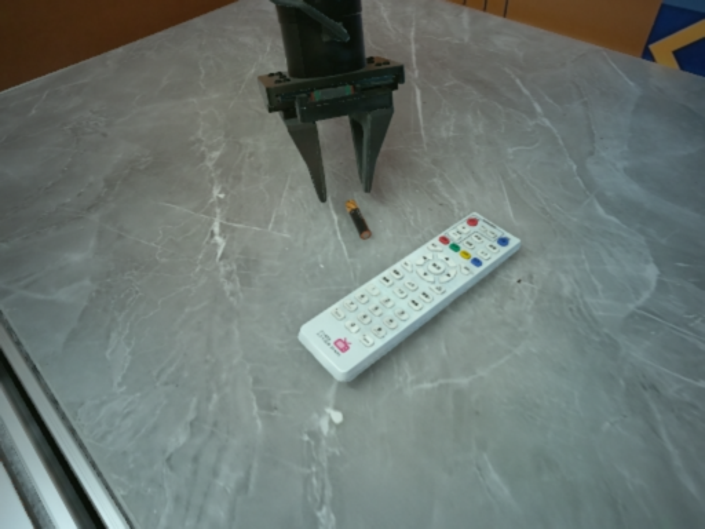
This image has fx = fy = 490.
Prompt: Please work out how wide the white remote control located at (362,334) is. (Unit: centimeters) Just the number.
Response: 5.0

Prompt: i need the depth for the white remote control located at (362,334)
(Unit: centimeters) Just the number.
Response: 32.1

